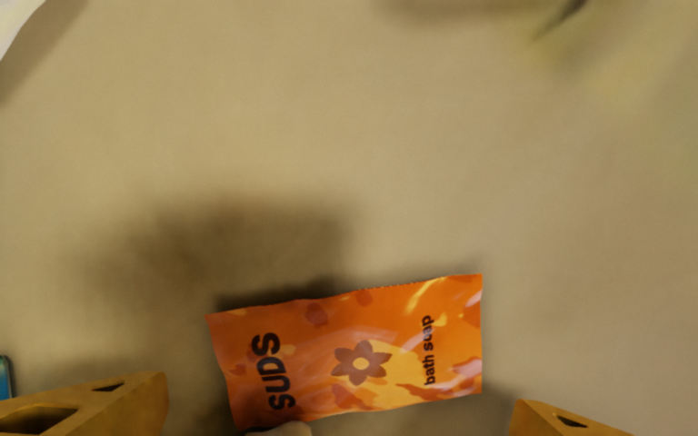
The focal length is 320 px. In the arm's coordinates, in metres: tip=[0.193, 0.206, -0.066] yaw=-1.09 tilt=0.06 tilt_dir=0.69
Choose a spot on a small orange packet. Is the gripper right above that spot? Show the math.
Small orange packet: pixel (422, 326)
Going straight down, the gripper lands at: (342, 371)
Offset right in the image ~ 0.021 m
Offset up in the image ~ 0.017 m
Image right, in the arm's axes = (cos(yaw), sin(yaw)) = (cos(-1.09), sin(-1.09)) = (0.462, -0.887)
Image up, in the arm's axes = (-sin(yaw), cos(yaw)) = (0.887, 0.462)
Move = offset right * image right + offset up * image up = 0.021 * (0.462, -0.887) + 0.017 * (0.887, 0.462) = (0.025, -0.011) m
New position = tip + move = (0.193, 0.206) + (0.025, -0.011) = (0.218, 0.195) m
Length of the move = sqrt(0.025**2 + (-0.011)**2) = 0.027 m
Lined up (within 0.02 m)? 0.027 >= 0.02, so no
